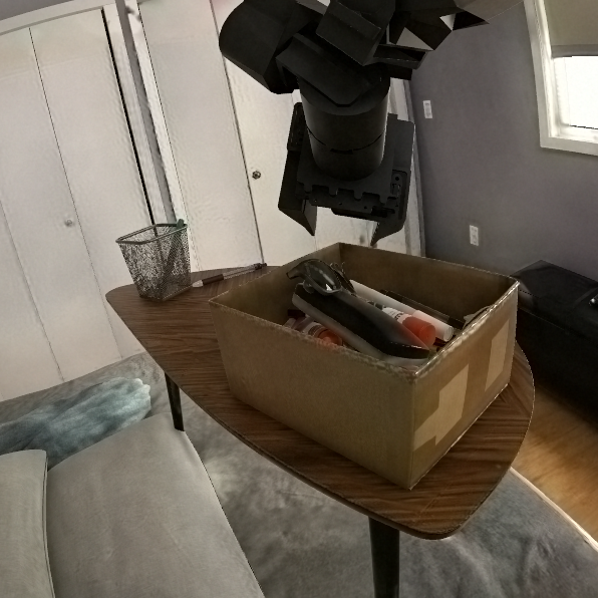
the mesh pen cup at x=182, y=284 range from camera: 82 centimetres
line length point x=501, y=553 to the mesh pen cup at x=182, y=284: 77 centimetres
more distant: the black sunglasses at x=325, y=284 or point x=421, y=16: the black sunglasses at x=325, y=284
